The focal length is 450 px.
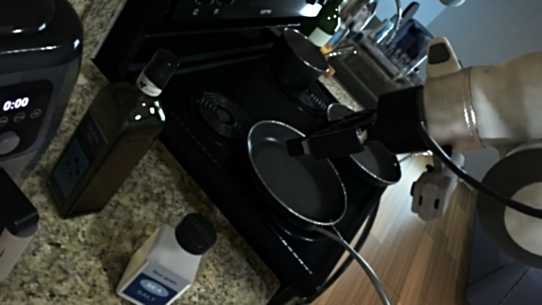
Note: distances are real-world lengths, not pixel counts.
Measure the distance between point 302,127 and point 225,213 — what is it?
17.07 inches

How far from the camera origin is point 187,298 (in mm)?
711

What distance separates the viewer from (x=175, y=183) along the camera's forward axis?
86.1 centimetres

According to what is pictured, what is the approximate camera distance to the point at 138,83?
1.817ft

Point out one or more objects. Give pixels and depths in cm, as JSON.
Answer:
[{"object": "dish rack", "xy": [395, 74], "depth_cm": 238.0}, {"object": "black frying pan", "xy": [284, 183], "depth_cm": 97.7}, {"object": "dark green bottle", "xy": [122, 123], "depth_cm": 55.0}, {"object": "small dark pot", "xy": [302, 69], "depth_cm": 125.8}]

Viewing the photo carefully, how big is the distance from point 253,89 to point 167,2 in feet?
1.386

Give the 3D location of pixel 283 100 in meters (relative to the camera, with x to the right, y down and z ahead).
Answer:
(0.035, -0.148, 1.265)

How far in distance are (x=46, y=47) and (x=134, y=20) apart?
1.537ft

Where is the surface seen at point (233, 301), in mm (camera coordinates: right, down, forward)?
(-65, 256, 766)

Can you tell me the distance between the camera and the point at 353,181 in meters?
1.224

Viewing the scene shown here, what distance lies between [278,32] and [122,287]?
0.983m

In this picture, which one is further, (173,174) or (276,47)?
(276,47)

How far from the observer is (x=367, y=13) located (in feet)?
7.286

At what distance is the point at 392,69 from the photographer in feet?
7.816

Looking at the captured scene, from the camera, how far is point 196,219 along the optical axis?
60.4 centimetres

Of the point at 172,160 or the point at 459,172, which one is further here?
the point at 172,160

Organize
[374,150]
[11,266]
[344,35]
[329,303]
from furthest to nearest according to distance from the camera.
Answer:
[329,303] → [344,35] → [374,150] → [11,266]

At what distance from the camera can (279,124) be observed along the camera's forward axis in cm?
104.7
